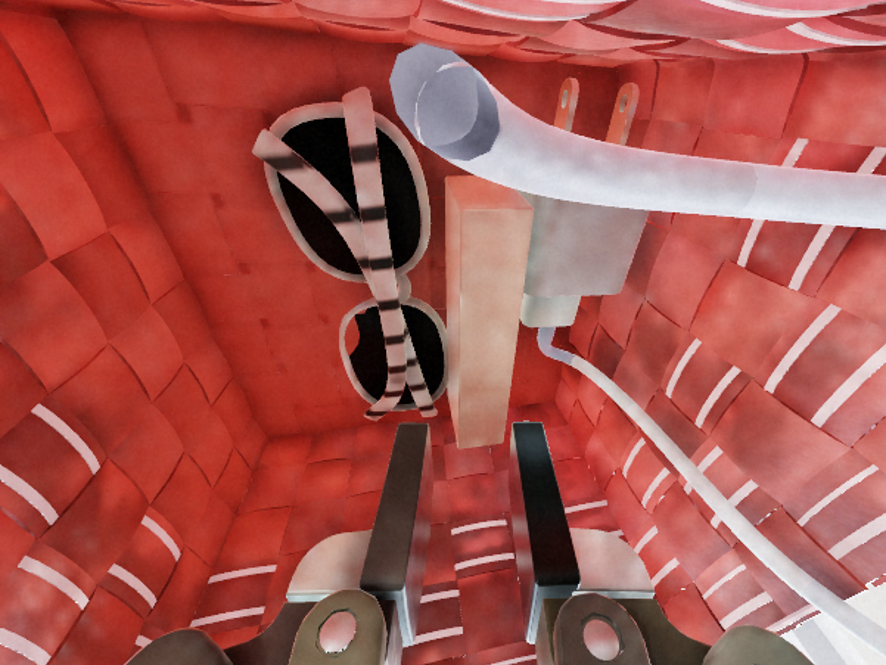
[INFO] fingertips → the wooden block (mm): 39
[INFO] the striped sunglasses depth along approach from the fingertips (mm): 12
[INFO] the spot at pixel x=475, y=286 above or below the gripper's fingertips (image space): above
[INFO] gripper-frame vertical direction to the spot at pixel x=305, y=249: up
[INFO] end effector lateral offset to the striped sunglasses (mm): left by 27
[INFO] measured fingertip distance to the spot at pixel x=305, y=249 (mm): 66
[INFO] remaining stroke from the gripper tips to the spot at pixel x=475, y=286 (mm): 9
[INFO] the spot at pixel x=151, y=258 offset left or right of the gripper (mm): left by 72
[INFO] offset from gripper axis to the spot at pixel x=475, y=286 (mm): right by 1, up by 41
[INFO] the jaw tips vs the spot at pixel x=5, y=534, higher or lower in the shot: higher
